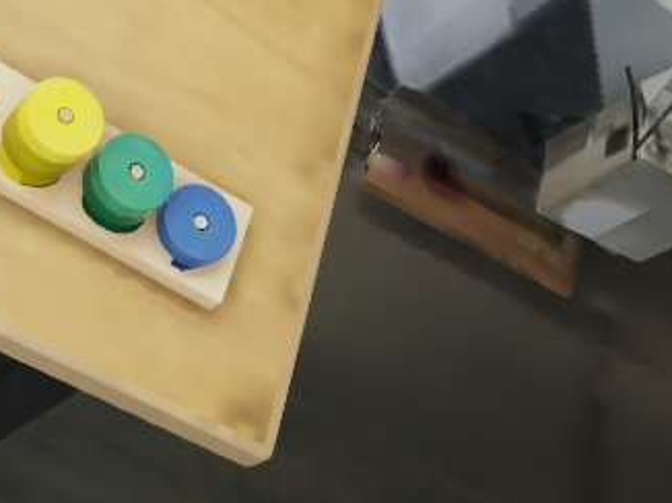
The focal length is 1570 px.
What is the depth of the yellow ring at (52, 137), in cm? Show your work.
Real size ≈ 3.7 cm
Opposite edges: (30, 90), (90, 150)
Apparent size = sqrt((90 - 30)^2 + (150 - 90)^2) = 85 px
Depth = focal length * real size / apparent size = 1570 * 3.7 / 85 = 68.3 cm
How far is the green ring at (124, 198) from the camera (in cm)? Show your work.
Real size ≈ 3.8 cm
Opposite edges: (103, 146), (162, 206)
Apparent size = sqrt((162 - 103)^2 + (206 - 146)^2) = 84 px
Depth = focal length * real size / apparent size = 1570 * 3.8 / 84 = 71.0 cm
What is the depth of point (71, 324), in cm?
69.2
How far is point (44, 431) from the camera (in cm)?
146.0
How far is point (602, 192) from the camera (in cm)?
162.6
